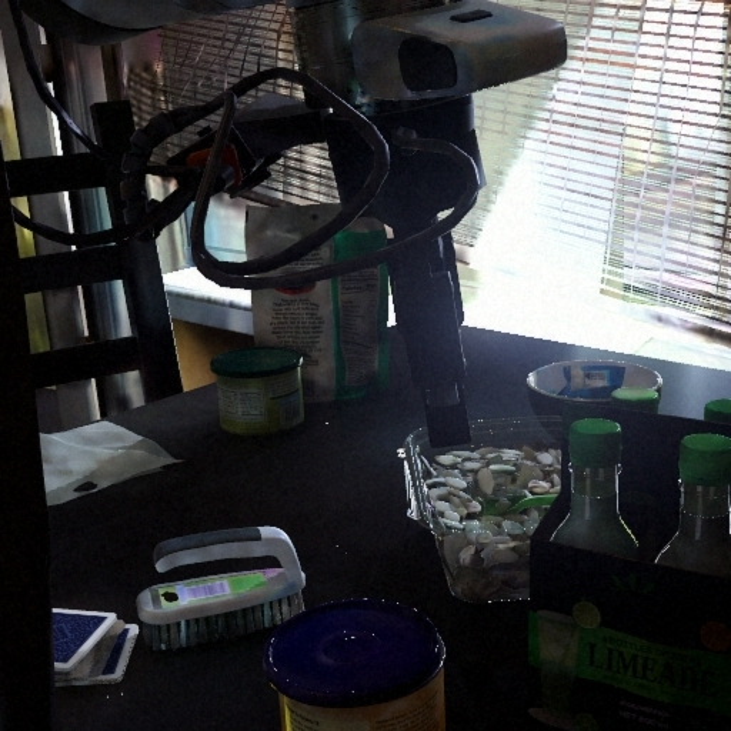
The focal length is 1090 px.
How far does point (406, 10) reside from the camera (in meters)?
0.484

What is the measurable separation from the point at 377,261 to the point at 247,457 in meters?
0.655

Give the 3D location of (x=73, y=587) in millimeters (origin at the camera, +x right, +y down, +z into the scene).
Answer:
(-205, 156, 766)

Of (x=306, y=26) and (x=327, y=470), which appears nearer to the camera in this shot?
(x=306, y=26)

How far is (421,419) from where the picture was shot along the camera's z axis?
106.4 cm

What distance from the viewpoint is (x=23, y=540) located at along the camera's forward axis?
8.8cm

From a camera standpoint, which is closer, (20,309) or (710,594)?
(20,309)

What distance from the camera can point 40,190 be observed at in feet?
4.797

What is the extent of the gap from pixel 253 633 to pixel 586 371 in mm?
359

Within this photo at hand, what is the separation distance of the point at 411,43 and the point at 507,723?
358 mm

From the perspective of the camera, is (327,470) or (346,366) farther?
(346,366)

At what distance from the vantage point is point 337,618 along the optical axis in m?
0.574

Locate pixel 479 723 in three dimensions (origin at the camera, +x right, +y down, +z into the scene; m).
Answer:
(0.062, 0.194, 0.591)

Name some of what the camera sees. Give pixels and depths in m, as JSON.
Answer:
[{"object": "green spoon", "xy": [493, 511], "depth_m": 0.778}, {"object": "chair", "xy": [50, 269], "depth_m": 1.470}, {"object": "round lid", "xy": [391, 648], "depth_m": 0.542}, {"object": "blue snack packet", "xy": [588, 377], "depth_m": 0.888}, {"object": "white napkin", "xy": [103, 453], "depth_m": 0.995}]

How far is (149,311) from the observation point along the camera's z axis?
4.964 ft

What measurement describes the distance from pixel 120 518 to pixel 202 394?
0.315 metres

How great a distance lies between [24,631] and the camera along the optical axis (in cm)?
8.9

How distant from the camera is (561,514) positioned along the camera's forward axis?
1.967 ft
